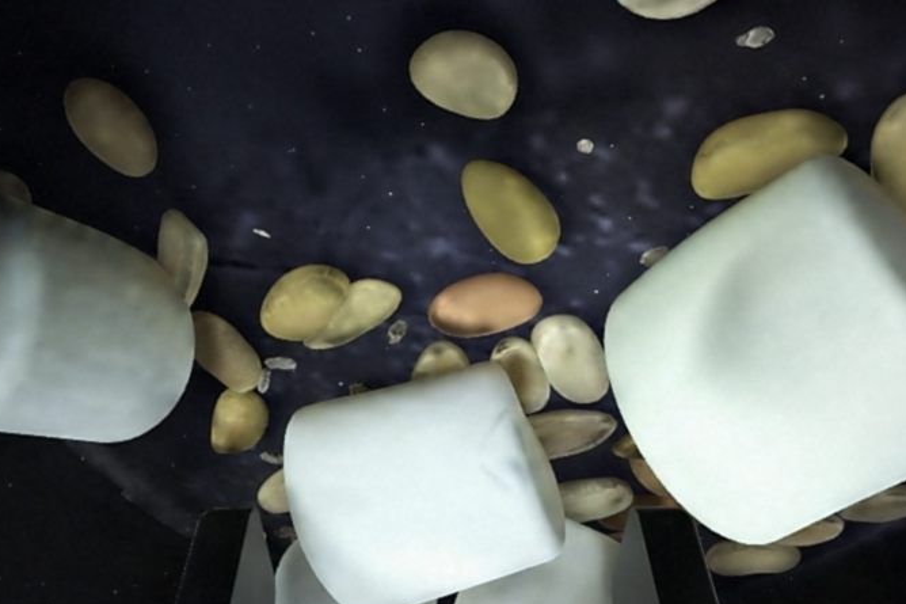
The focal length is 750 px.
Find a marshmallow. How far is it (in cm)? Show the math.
Position in the image: (488, 490)
Opposite edges: (293, 525), (545, 453)
Span in the image = √((545 - 293)² + (525 - 453)²) = 262 px
Actual span ≈ 3.4 cm
Depth = focal length · actual span / span in the image = 750 · 3.4 / 262 = 9.7 cm
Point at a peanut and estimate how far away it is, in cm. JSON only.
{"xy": [134, 151], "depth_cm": 8.7}
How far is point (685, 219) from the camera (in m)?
0.094
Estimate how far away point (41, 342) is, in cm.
7.6
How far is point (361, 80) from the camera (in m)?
0.085
